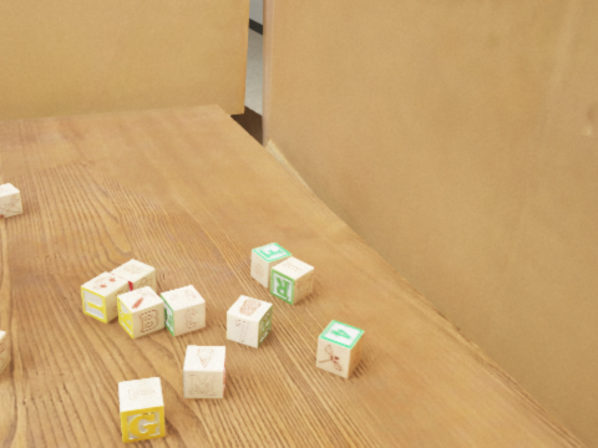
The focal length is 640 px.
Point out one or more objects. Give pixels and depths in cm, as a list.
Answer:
- cube (292, 274): 60.2 cm

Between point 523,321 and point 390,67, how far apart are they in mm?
299

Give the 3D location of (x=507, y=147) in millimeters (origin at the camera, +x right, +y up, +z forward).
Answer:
(167, 62, 519)

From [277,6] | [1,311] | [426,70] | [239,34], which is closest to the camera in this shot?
[1,311]

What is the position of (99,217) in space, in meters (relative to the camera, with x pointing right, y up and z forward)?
(-0.235, 0.008, 0.745)

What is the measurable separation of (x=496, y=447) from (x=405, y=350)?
118 millimetres

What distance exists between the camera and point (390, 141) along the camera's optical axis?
693 millimetres

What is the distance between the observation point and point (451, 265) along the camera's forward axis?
2.004ft

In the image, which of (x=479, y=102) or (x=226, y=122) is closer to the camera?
(x=479, y=102)

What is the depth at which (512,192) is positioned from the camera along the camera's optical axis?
0.52 meters

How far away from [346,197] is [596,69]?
415 mm

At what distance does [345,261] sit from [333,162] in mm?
200

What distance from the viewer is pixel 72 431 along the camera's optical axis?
45.3 centimetres

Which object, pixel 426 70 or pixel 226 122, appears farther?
pixel 226 122

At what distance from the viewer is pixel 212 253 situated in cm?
68.8

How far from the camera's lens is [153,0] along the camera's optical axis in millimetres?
1045

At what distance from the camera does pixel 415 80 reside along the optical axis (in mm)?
633

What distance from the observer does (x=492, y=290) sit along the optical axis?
1.831 ft
